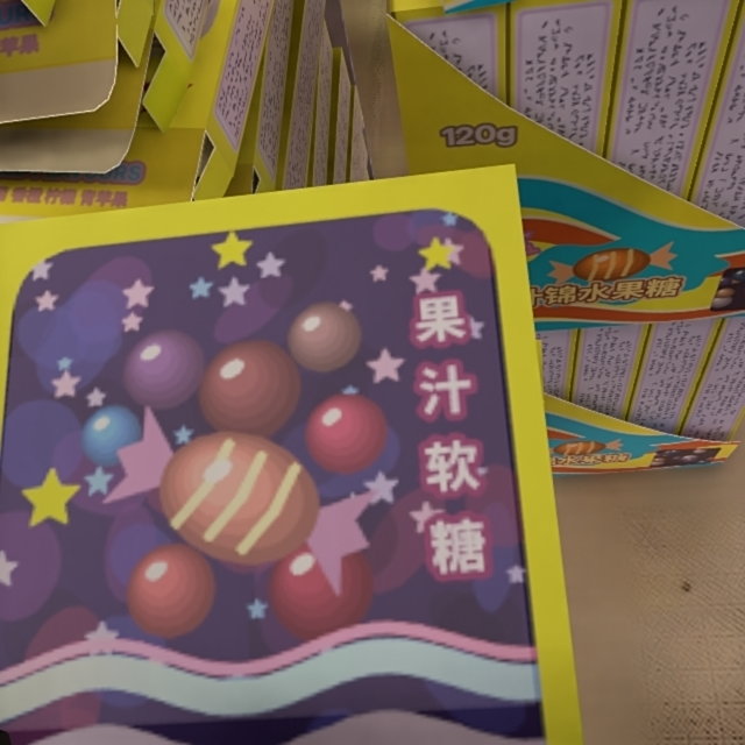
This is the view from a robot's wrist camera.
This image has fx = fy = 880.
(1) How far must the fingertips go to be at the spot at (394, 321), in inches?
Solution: 2.7
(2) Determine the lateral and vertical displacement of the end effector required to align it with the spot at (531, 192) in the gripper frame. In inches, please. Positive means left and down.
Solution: -1.6, -1.3
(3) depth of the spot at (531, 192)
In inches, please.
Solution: 10.5
